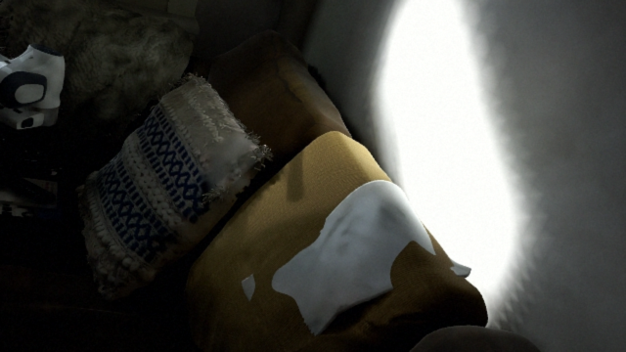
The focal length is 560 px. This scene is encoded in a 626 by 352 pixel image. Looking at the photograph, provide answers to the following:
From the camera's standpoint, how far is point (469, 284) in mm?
834

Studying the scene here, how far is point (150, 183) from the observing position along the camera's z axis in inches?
47.45

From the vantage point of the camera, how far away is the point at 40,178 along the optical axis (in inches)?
56.32

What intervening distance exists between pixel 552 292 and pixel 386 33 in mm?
766

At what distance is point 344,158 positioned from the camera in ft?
3.458

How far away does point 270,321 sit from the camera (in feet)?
2.868

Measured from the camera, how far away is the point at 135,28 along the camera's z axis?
63.47 inches

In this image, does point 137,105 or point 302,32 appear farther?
point 302,32

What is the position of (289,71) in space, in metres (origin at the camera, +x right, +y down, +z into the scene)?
(-0.062, -0.269, 1.447)

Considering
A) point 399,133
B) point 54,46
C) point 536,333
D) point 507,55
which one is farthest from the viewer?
point 54,46

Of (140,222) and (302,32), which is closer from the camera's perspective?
(140,222)

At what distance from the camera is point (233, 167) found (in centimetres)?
113.7

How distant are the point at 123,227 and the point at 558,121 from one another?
85.5 centimetres

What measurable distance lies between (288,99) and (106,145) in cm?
66.2

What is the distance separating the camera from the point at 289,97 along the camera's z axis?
1324 mm

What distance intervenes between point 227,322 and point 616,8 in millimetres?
781

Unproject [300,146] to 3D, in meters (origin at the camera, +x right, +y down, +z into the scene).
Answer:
(-0.027, -0.065, 1.216)
